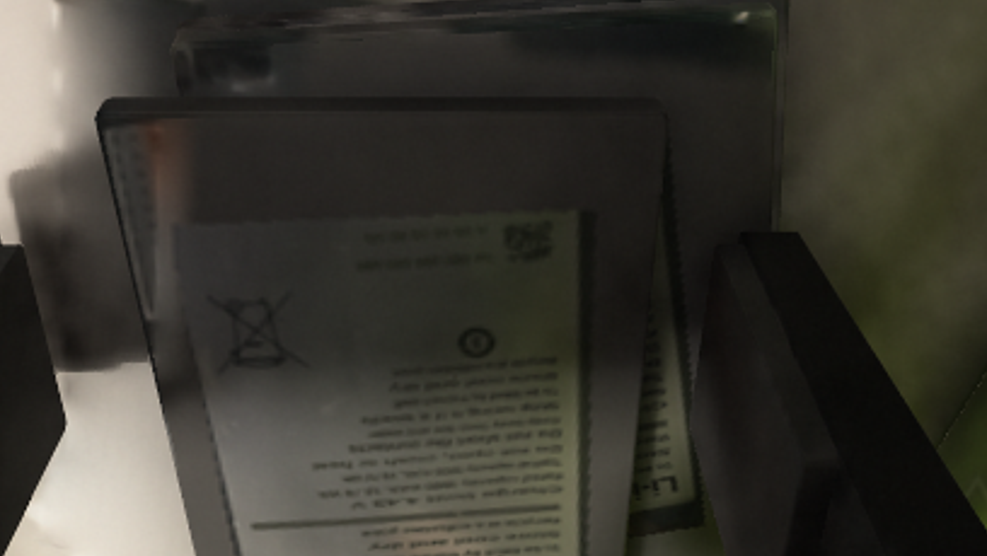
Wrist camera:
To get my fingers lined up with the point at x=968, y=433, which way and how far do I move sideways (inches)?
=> right by 3.1 in
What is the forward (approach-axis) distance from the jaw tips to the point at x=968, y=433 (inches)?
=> 0.2 in
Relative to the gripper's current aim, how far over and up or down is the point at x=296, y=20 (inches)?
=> left by 0.3 in / up by 1.5 in
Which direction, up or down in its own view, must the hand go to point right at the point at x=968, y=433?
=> down
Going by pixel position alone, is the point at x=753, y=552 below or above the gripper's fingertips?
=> below
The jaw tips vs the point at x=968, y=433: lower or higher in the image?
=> higher
